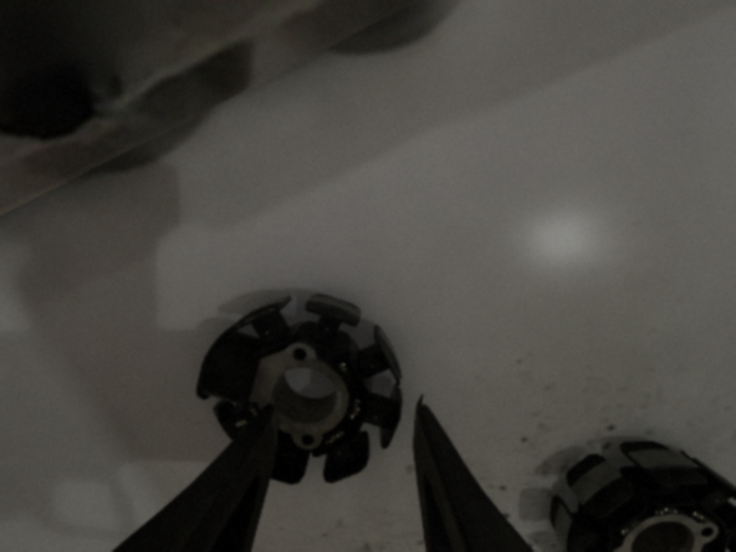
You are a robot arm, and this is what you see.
Between pixel (424,526) and the black eight pole stator at (322,347), how far is it in m? Answer in a sentence.
Answer:
Measured in 3D, the distance from the black eight pole stator at (322,347) to pixel (424,526) is 0.064 metres.
What distance separates pixel (429,498) from the camera in m? Answer in a sentence.
Answer:
By my estimate, pixel (429,498) is 0.079 metres from the camera.
If I drew a straight line from pixel (250,15) to pixel (140,58), how long would it be in m? Tell me briefly.
Answer:
Straight-line distance, pixel (250,15) to pixel (140,58): 0.040 metres.
Give me the range from the camera to the black eight pole stator at (322,347). I need it in m. Answer in a sentence.
Answer:
Relative to the camera, the black eight pole stator at (322,347) sits at a depth of 0.107 metres.
I want to know how far pixel (250,15) is from the camera. I need it in m. Answer in a sentence.
Answer:
The range from the camera to pixel (250,15) is 0.087 metres.
Which one is closer to the lens, pixel (140,58) or pixel (590,463), in this image? Answer in a sentence.
Answer:
Of pixel (140,58) and pixel (590,463), the camera is closer to pixel (140,58).
Which is at less depth: pixel (331,467) or pixel (108,68)? Answer in a sentence.
Answer:
Of pixel (331,467) and pixel (108,68), nearest the camera position is pixel (108,68).
